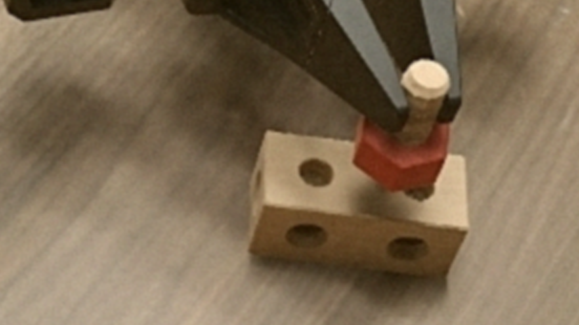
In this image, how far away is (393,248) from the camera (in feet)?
1.844

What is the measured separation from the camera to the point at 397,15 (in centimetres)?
53.8

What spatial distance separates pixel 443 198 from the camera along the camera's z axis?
554 millimetres

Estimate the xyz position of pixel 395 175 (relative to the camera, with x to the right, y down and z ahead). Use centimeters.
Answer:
(2.9, 0.3, 52.1)

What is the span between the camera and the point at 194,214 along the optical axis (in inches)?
22.29

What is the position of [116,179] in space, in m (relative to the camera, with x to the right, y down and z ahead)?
(-0.051, 0.005, 0.568)

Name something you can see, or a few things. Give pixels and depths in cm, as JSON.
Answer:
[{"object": "red screw", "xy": [376, 158], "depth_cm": 52.1}]

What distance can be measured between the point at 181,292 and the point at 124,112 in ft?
0.214

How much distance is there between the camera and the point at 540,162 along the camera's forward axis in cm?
60.4

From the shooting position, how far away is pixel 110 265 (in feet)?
1.805

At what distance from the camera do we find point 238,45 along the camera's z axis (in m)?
0.608

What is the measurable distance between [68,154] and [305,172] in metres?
0.071

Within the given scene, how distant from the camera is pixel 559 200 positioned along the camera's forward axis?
0.596 metres

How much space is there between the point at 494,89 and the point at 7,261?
0.171 meters
